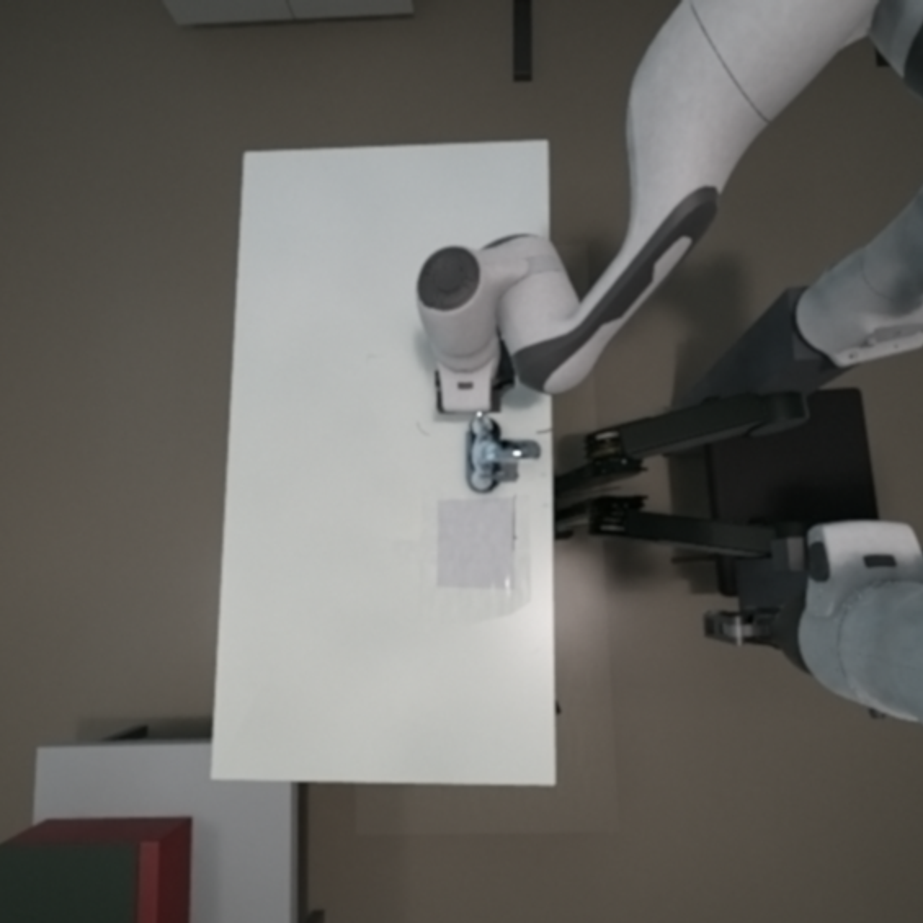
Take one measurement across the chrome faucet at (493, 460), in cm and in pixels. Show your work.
Real size ≈ 11.1 cm
Edges: (477, 493), (505, 439)
Size in pixels = √((505 − 477)² + (493 − 439)²) = 61 px
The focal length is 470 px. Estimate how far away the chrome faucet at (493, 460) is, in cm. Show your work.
Distance = focal length × real size ÷ size in pixels = 470 × 11.1 ÷ 61 = 85.5 cm
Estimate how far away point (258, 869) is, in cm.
121.7
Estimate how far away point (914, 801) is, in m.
1.45
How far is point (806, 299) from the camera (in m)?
0.83
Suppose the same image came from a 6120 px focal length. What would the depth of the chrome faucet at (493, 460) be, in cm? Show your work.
Distance = focal length × real size ÷ size in pixels = 6120 × 11.1 ÷ 61 = 1113.6 cm
